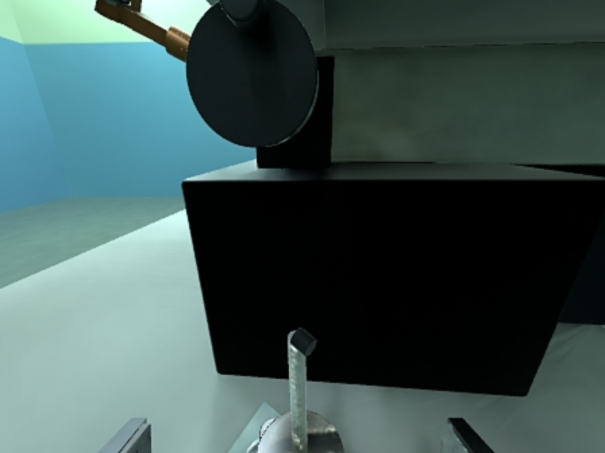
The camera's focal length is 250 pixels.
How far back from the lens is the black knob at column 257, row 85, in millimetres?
97 millimetres
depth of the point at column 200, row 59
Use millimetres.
96 millimetres
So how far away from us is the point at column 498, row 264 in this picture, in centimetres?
12.7 centimetres
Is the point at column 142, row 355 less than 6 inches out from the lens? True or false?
False
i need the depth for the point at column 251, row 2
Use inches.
3.0 inches
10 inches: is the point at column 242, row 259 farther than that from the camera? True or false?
False
